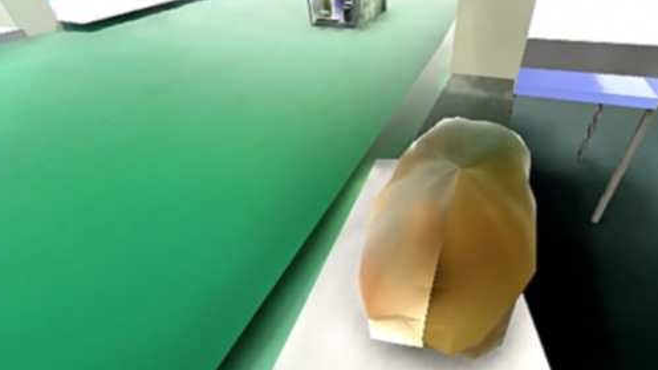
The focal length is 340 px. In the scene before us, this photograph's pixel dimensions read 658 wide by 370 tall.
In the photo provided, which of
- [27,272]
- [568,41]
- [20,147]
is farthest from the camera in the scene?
[568,41]

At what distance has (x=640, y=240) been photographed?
3.004 feet

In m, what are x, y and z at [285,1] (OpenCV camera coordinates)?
(-0.049, -0.253, 0.486)

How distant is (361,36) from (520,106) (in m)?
1.801

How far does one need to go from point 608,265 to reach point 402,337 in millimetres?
1178

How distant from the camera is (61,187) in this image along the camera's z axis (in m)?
0.162

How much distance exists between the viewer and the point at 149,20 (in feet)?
1.401

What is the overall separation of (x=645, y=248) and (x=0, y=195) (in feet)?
4.498

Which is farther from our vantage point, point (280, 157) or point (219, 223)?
point (280, 157)

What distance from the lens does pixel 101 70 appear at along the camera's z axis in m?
0.287

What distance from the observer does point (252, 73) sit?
0.847ft

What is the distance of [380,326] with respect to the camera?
7.2cm

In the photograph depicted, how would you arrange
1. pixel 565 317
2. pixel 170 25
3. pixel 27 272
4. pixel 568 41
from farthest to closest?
1. pixel 565 317
2. pixel 170 25
3. pixel 568 41
4. pixel 27 272

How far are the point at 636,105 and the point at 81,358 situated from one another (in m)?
1.140

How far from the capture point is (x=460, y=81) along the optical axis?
199 mm

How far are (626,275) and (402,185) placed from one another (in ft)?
3.861

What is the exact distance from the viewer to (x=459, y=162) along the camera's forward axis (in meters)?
0.087

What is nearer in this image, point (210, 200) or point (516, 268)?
point (516, 268)

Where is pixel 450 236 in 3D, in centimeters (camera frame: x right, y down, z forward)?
(2.7, 1.1, 6.8)

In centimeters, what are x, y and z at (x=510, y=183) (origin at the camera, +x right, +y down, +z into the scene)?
(4.8, 0.0, 8.0)

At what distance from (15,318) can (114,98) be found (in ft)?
0.535

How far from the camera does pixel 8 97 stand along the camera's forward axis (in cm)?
25.5

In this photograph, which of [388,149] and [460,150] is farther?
[388,149]
